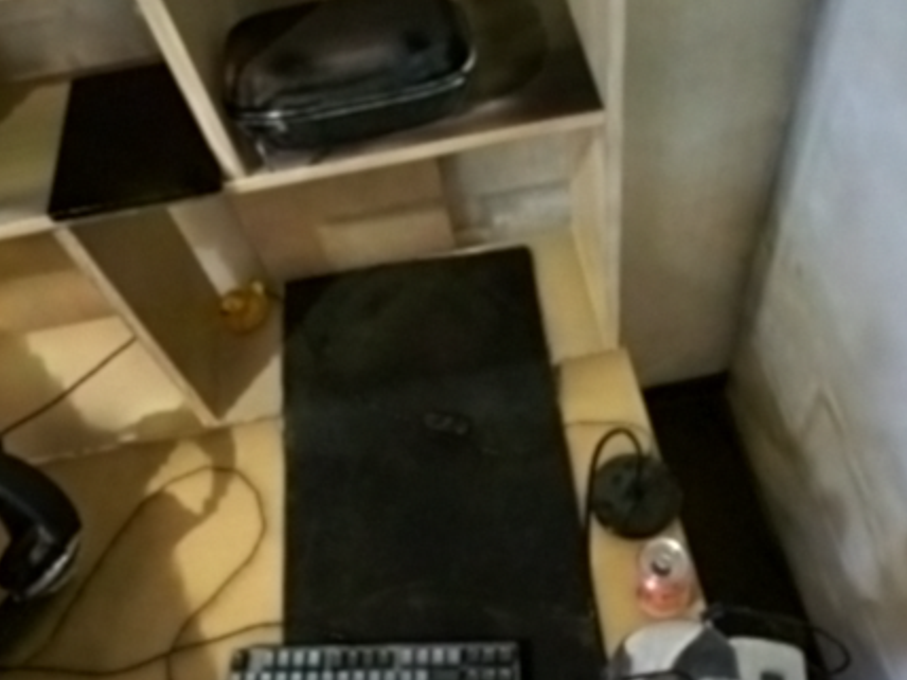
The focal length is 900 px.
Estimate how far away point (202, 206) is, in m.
1.342
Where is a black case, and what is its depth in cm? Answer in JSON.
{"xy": [291, 49], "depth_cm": 86.3}
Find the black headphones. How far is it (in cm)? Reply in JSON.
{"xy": [49, 560], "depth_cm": 104.9}
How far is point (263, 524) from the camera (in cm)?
122.9
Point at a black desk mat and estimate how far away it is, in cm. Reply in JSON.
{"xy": [414, 511], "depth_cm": 121.8}
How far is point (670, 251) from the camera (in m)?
1.631
